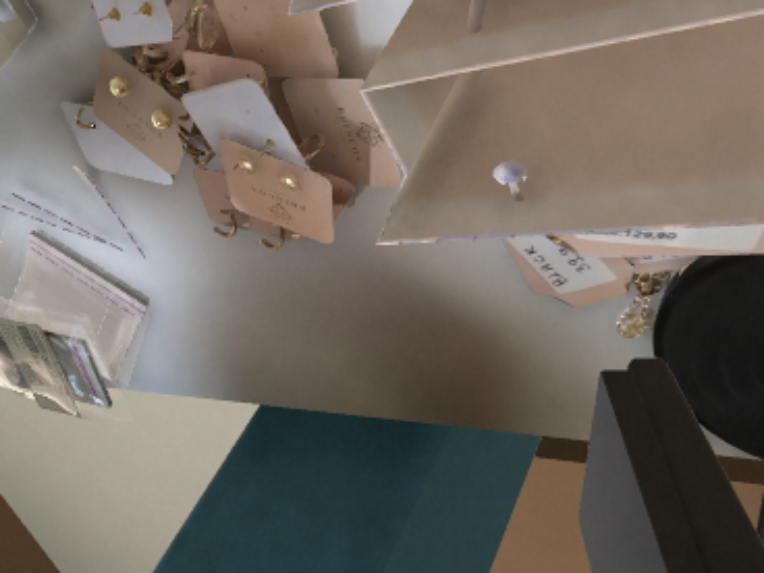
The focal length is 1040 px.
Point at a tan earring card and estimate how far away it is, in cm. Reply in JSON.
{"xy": [135, 108], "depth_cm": 45.6}
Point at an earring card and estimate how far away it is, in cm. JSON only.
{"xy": [273, 200], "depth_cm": 42.2}
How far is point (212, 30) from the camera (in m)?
0.425
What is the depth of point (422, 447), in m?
0.616
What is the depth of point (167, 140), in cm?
45.6
